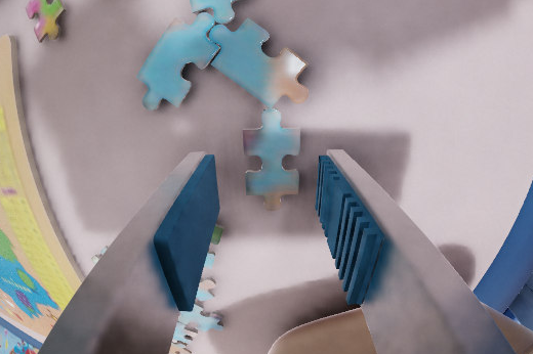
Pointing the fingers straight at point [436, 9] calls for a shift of 7.1 cm right and 7.2 cm up.
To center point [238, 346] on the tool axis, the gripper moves 2.3 cm left and 14.2 cm down.
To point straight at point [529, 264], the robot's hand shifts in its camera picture down.
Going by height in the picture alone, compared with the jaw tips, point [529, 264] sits lower.
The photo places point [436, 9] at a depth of 7.1 cm.
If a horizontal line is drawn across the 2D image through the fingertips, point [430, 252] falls below it.
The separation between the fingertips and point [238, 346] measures 14.4 cm.
